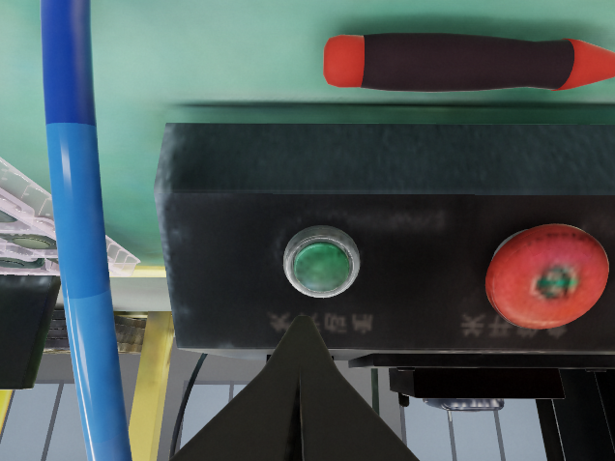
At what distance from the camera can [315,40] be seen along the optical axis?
4.62 inches

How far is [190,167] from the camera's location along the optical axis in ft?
0.457

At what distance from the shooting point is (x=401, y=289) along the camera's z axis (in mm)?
151

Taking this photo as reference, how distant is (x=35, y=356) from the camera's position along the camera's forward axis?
35.7cm

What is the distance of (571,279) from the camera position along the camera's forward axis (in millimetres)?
128

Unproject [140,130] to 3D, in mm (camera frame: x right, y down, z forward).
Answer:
(-72, -44, 167)

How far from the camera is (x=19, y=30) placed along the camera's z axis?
0.116m

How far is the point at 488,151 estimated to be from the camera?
0.456ft

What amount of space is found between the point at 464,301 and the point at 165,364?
737mm

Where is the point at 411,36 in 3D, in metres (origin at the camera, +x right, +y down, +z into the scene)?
(0.030, -0.056, 0.107)

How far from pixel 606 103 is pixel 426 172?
7.9cm

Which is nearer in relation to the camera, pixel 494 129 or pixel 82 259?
pixel 82 259

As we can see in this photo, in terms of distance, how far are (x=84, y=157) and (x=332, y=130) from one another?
0.284 ft

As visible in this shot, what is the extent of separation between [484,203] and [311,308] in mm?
76

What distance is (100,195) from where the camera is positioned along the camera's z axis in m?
0.087

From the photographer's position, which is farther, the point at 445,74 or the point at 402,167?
the point at 402,167

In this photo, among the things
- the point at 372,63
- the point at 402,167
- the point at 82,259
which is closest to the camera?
the point at 82,259

